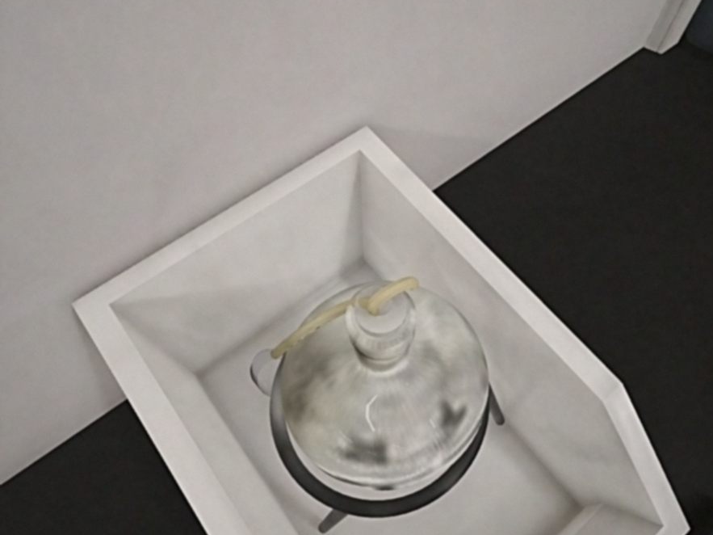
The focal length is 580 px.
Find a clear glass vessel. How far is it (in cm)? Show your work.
Pixel: (341, 402)
Edge pixels: (306, 455), (473, 329)
Size in pixels = √((473 − 306)² + (455 − 329)²) = 209 px
True size ≈ 6.7 cm
Depth = focal length × true size ÷ size in pixels = 580 × 6.7 ÷ 209 = 18.6 cm
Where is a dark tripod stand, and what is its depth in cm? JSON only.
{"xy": [358, 509], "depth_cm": 19.3}
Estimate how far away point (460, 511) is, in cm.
30.7
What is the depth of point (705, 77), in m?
0.47
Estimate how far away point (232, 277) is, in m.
0.29
